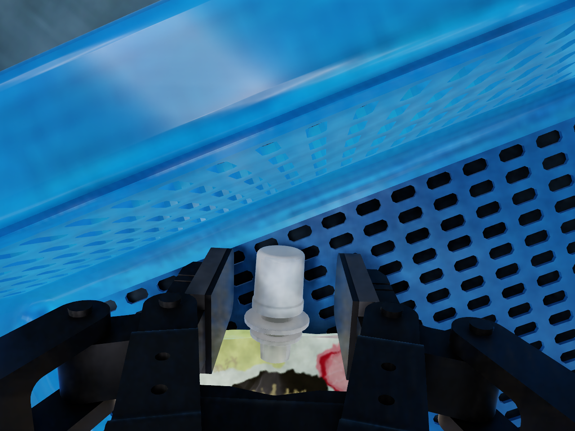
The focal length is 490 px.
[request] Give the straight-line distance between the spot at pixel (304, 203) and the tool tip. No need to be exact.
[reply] 3 cm
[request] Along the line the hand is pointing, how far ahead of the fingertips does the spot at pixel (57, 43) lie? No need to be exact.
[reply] 2 cm
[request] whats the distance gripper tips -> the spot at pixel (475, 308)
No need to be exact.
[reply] 7 cm
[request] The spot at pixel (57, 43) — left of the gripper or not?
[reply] yes
